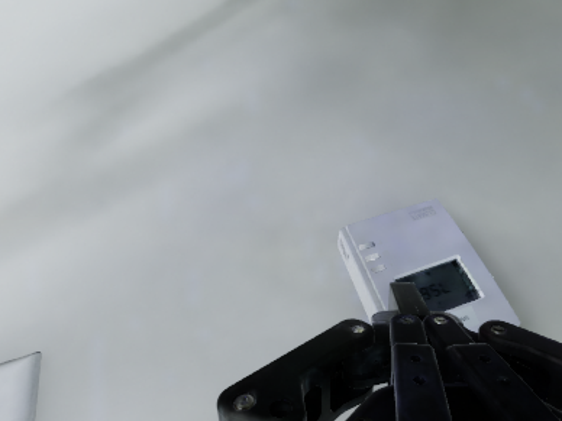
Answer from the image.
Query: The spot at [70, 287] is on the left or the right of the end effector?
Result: Left.
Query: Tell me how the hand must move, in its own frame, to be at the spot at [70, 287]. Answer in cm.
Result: 23.3 cm left, 2.9 cm down, 7.5 cm forward.
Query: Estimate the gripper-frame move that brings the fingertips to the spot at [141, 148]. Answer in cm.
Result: 22.8 cm left, 7.1 cm up, 19.3 cm forward.
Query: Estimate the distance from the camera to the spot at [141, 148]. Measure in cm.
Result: ~34.3 cm.
